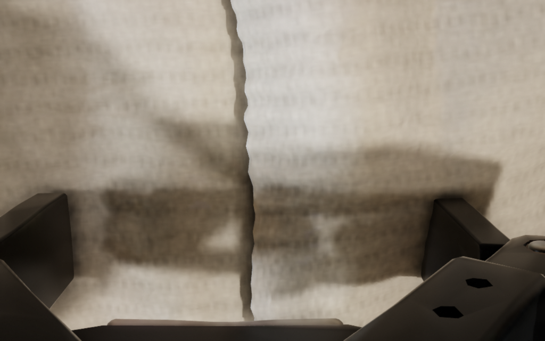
### How far away does the spot at pixel (193, 336) sit from the point where this was shot? No need to be exact. Write numbers in words.
seven centimetres

### How much distance separates the camera from the spot at pixel (323, 274)? No need to be exact. Write numbers in words.
thirteen centimetres

### If I'm looking through this camera, how far away is the spot at pixel (2, 195)? No need to be exact. Write numbers in words.
fourteen centimetres

### distance from camera to the spot at pixel (541, 53)? No need to be exact. Write numbers in words.
twelve centimetres

### How far does the camera sit from the spot at pixel (429, 11)? No need to be exact. Write numbers in words.
twelve centimetres

### Say the depth of the spot at pixel (422, 157). No need to be exact. Write numbers in words.
twelve centimetres

### Between the spot at pixel (541, 53) and the spot at pixel (422, 157), how far is it? No need to be exact. Write numbers in words.
three centimetres

### So how far away from us is the spot at pixel (309, 317) in this picture? No need to be exact. Write numbers in words.
fourteen centimetres

